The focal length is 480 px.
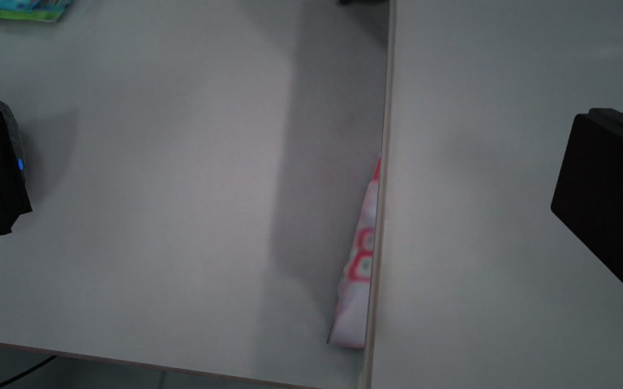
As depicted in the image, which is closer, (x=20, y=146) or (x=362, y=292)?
(x=362, y=292)

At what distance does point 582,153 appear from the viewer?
80mm

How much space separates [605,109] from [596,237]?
23 millimetres

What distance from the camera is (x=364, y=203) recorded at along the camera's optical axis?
1.372 ft

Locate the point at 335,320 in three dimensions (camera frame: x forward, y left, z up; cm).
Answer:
(37.9, -1.9, -10.0)

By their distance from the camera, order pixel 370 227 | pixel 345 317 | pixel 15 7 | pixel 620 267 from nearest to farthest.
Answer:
pixel 620 267 < pixel 345 317 < pixel 370 227 < pixel 15 7

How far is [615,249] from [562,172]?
0.019 m

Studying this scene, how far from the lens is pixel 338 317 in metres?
0.378

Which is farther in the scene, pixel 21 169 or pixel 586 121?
pixel 21 169

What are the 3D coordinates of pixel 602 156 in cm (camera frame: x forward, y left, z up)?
(7.5, -4.5, 0.6)

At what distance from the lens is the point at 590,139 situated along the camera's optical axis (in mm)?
78

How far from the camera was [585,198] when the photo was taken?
0.079m

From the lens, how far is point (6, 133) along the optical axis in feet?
0.257

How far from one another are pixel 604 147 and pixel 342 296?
0.325 meters

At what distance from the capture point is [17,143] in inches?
16.41

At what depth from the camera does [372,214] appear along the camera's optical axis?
1.358 ft

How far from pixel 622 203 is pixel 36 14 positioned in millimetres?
560
